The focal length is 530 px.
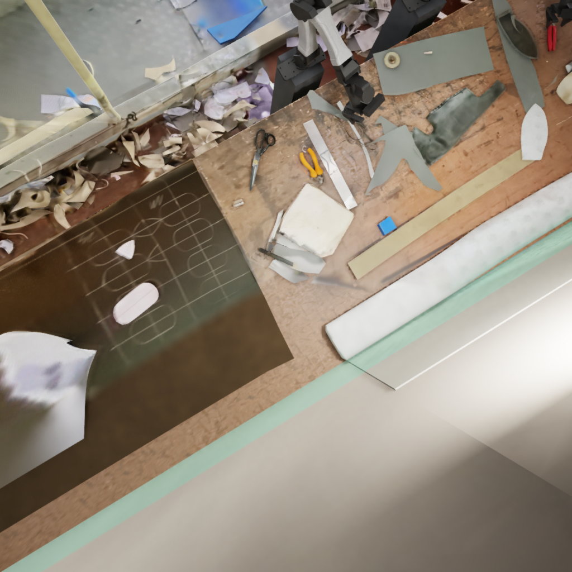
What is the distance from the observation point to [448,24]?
2.196 metres

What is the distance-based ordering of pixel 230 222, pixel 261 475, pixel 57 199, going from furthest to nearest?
pixel 57 199 → pixel 230 222 → pixel 261 475

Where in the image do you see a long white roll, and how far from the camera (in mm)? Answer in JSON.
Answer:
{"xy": [452, 267], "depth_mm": 2099}

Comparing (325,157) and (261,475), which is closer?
(261,475)

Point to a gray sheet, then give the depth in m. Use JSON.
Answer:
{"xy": [409, 75], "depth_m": 2.174}

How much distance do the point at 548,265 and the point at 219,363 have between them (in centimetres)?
123.9

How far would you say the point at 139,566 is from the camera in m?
1.257

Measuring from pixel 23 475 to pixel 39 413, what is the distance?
0.245m

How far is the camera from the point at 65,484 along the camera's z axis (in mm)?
2017

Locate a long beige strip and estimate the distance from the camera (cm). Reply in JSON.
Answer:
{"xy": [484, 181], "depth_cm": 218.5}

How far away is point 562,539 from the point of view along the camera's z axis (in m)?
0.601

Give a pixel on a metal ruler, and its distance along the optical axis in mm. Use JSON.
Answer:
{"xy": [318, 147], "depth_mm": 2133}

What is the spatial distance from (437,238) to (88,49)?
2184 millimetres

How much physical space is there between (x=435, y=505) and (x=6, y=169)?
2709 mm

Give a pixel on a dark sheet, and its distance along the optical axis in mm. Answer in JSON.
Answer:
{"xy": [147, 373], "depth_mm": 2051}

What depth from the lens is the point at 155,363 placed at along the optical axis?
205.5cm

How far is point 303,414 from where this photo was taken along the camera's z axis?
1.718 metres

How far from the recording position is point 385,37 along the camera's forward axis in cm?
251.8

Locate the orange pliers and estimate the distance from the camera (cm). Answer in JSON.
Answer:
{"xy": [318, 176], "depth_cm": 211.9}

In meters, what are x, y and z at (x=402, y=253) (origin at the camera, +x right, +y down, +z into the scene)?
(0.477, -0.134, 2.155)

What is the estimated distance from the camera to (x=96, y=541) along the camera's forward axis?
1664 mm

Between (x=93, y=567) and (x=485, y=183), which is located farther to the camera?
(x=485, y=183)

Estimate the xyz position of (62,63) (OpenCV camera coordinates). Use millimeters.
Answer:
(-1234, -1227, 2907)
